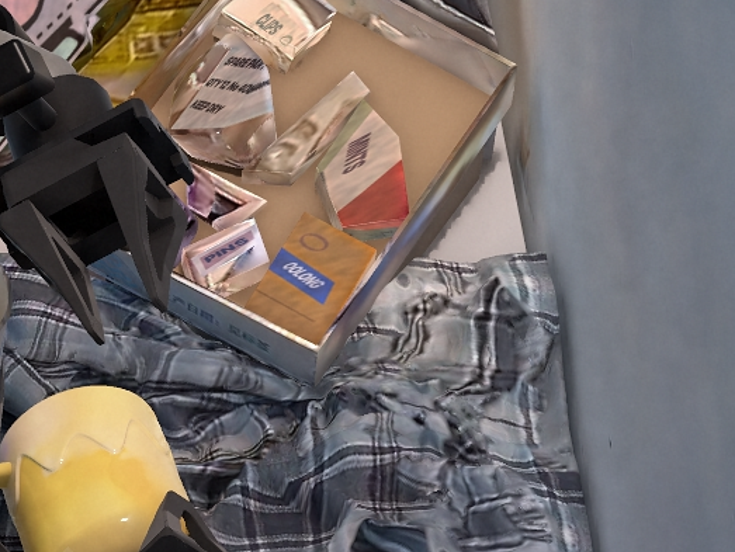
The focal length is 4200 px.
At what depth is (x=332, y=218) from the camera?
8.114 ft

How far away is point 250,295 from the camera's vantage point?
244.7 centimetres

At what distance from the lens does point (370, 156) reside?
248.3cm

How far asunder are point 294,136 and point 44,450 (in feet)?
1.696

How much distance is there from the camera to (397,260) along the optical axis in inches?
96.76

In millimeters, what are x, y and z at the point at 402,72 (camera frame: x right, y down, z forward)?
(21, -124, 2545)

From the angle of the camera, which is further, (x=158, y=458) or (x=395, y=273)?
(x=395, y=273)

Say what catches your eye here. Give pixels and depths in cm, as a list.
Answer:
- small clear plastic packet (232, 106): 248.4 cm
- small white carton (287, 16): 252.9 cm

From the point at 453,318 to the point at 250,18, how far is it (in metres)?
0.230

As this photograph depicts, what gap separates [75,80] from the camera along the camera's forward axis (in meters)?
2.137

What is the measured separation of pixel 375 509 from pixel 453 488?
0.048 m

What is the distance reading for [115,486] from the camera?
6.536ft

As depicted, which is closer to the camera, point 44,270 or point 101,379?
point 44,270

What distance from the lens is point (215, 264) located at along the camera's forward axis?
95.91 inches

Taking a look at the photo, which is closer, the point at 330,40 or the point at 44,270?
the point at 44,270

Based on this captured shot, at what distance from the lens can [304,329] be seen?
95.00 inches

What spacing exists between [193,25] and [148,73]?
0.048 metres

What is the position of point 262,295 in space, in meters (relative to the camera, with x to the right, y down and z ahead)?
(-0.061, 0.011, 2.423)
